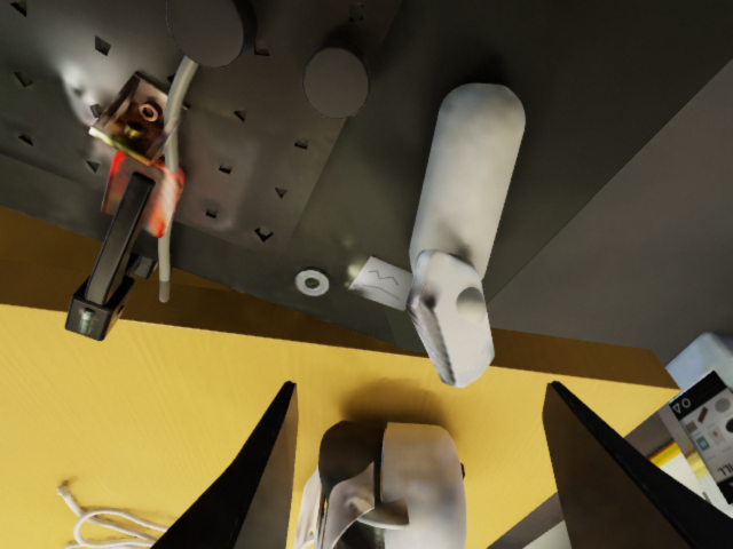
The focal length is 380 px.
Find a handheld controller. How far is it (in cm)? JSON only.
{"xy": [452, 270], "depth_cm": 15.3}
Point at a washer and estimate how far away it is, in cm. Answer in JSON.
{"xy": [305, 275], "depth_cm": 21.5}
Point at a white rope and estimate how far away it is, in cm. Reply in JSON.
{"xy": [132, 516], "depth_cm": 44.3}
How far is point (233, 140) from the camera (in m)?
0.159
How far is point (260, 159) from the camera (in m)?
0.164
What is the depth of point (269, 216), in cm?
18.2
